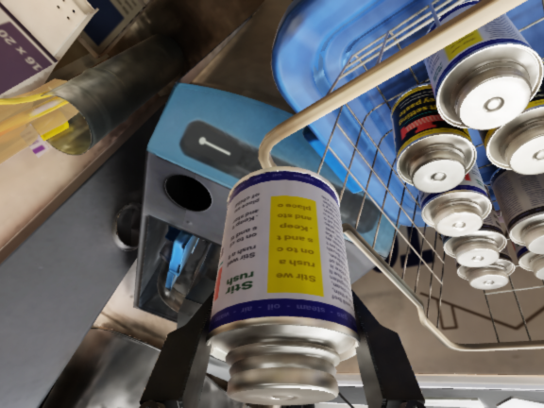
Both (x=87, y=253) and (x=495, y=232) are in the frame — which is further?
(x=87, y=253)

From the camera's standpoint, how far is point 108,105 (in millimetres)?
856

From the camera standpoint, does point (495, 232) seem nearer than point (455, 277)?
Yes

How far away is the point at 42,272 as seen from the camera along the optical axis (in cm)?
78.2

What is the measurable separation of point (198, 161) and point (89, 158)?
0.702 m

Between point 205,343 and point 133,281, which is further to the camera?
point 133,281

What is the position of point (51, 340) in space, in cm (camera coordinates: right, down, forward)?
(-53.2, 33.1, 76.6)

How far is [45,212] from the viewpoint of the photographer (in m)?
0.843

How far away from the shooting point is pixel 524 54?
19.5 centimetres

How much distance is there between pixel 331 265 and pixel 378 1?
252mm

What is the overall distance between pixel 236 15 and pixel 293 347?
46.81 inches

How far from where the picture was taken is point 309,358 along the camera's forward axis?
112 millimetres

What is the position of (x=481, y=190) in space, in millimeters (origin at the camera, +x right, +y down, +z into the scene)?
(211, -14, 299)

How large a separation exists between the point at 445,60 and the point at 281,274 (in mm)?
209

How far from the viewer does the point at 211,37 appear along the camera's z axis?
1.134m

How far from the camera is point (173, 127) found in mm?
501

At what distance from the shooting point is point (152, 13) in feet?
3.693

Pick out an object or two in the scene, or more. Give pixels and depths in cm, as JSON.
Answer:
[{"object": "can", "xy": [268, 301], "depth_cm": 11.4}, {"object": "dark hollow cylinder", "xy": [158, 66], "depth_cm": 106.0}, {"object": "wire basket", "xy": [357, 87], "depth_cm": 16.3}]
